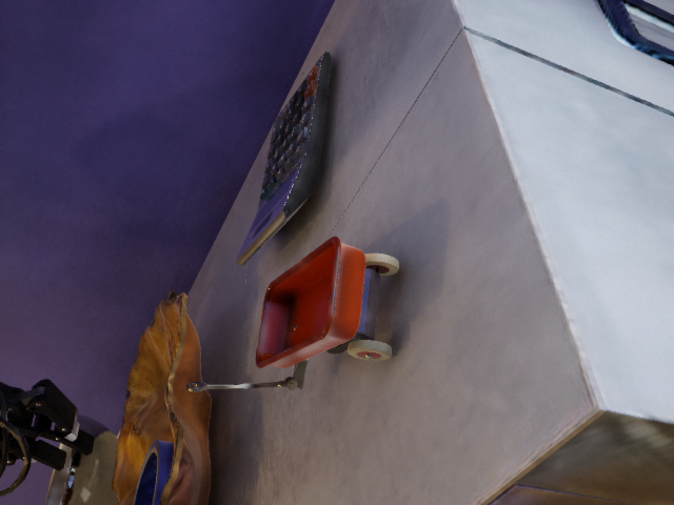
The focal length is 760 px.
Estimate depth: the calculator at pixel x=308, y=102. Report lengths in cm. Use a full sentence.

The calculator at pixel x=308, y=102 lies at roughly 55.1 cm from the camera.

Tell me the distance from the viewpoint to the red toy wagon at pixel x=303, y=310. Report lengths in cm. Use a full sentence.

From where the picture was taken, the red toy wagon at pixel x=303, y=310 is about 41.7 cm away.

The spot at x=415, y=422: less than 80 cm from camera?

yes

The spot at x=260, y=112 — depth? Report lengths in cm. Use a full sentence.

The distance between the camera and the spot at x=260, y=112 comes out to 71.8 cm.

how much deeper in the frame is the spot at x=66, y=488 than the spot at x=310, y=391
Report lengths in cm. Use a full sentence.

Compared with the spot at x=310, y=391, the spot at x=66, y=488 is farther from the lens by 36.2 cm.

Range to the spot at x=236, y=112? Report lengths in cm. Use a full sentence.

In this image, the depth of the spot at x=236, y=112 is roughly 71.6 cm.

